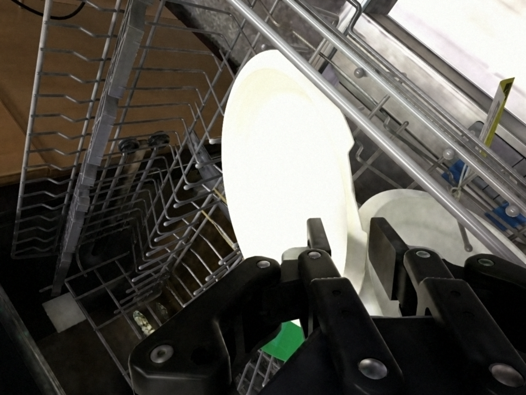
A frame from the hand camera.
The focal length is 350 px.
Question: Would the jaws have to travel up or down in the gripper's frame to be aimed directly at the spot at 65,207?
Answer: down

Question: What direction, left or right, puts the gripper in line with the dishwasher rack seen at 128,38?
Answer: left

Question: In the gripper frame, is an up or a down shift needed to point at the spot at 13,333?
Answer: down

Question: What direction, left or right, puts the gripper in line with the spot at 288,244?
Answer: left

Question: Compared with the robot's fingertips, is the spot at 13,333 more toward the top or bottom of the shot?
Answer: bottom

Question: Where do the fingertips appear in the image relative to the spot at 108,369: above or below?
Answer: above

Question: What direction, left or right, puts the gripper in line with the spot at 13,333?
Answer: left

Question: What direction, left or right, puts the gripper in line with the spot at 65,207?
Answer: left

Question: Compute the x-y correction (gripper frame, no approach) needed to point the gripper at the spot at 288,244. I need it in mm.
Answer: 24 to the left and 41 down

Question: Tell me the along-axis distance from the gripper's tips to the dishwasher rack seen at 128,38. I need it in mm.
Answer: 97

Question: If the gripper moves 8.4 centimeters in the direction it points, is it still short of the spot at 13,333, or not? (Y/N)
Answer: Y

